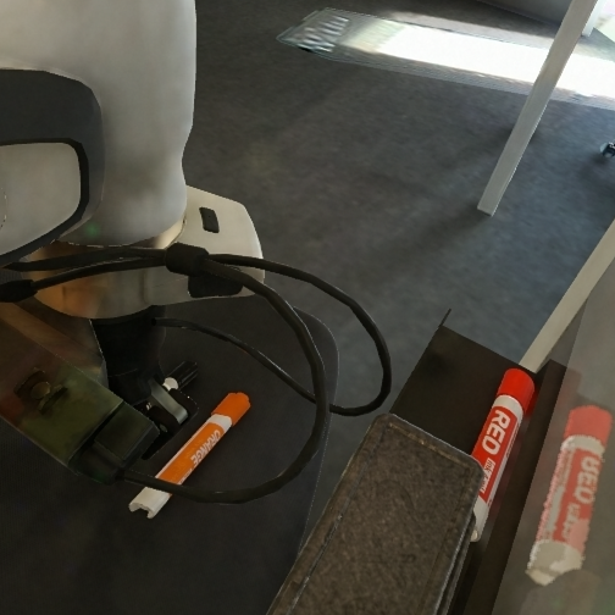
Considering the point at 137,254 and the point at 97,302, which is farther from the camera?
the point at 97,302

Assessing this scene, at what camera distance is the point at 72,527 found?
418mm

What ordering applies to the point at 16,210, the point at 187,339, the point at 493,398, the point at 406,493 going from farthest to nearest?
the point at 187,339
the point at 493,398
the point at 406,493
the point at 16,210

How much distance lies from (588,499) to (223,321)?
39.7 centimetres

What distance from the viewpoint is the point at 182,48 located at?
25.3 centimetres

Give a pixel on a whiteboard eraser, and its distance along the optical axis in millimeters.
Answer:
[392,528], 238 millimeters

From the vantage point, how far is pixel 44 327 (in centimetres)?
30.9

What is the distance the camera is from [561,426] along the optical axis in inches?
12.91

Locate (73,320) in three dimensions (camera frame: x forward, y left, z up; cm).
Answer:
(31.7, 12.2, -0.7)

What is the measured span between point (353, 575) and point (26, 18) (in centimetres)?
22.1

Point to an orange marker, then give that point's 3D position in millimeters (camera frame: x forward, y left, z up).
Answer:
[183,463], at (458, 93, -116)

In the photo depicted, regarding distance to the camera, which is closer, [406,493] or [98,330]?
[406,493]

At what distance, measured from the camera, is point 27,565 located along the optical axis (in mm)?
391

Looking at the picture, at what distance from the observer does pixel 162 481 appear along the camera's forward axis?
0.266 m

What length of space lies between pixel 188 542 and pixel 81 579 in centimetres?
7.5

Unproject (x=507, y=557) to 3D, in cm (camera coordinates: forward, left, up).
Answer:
(29.5, -9.2, -11.6)

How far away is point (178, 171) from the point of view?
0.992 feet

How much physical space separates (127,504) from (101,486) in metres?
0.025

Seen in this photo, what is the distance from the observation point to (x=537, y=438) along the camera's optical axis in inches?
13.90
